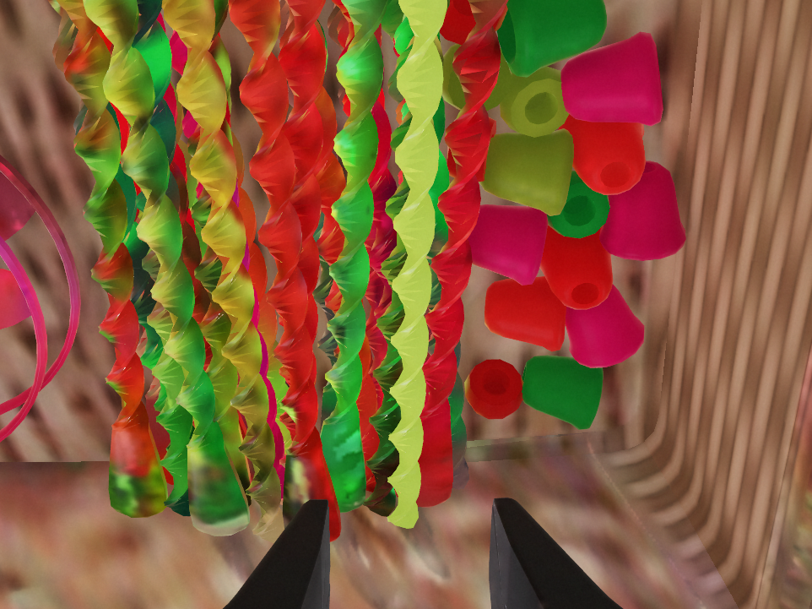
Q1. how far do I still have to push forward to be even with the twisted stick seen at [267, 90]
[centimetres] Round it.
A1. 9 centimetres

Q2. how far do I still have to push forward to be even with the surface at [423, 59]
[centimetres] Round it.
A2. 8 centimetres

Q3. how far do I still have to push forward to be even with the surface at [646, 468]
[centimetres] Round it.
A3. 15 centimetres

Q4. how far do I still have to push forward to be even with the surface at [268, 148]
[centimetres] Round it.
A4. 9 centimetres

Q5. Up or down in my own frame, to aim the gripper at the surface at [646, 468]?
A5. down

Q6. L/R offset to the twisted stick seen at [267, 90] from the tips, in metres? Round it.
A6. left: 0.03 metres

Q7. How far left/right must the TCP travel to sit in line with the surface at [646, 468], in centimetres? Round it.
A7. right: 8 centimetres

